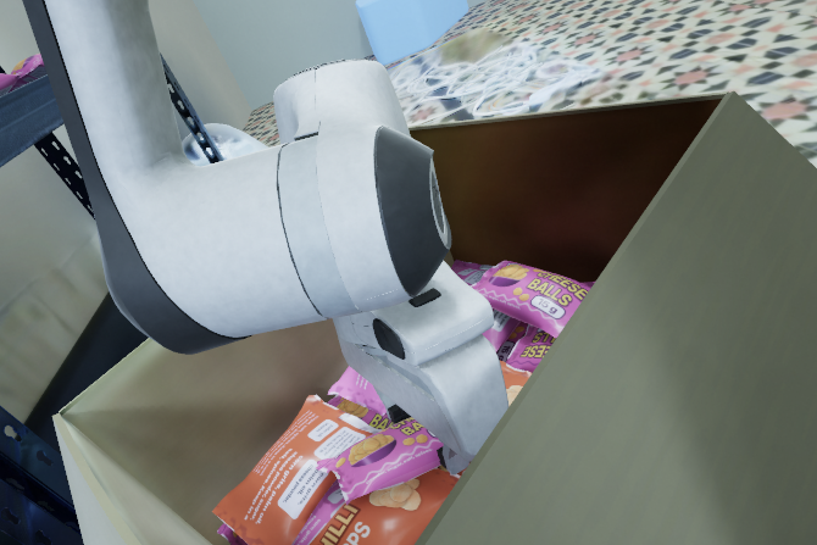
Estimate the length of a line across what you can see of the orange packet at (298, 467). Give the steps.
Physical size ≈ 14.0 cm
Endpoints: (244, 541), (341, 411)
Size in the image = √((341 − 244)² + (541 − 411)²) = 162 px
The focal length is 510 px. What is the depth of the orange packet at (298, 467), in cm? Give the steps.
Depth = focal length × physical size ÷ size in the image = 510 × 14.0 ÷ 162 = 44.1 cm
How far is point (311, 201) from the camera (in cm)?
22.9
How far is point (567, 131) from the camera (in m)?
0.44
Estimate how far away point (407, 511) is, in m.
0.38
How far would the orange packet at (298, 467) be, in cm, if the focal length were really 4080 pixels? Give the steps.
Depth = focal length × physical size ÷ size in the image = 4080 × 14.0 ÷ 162 = 352.6 cm
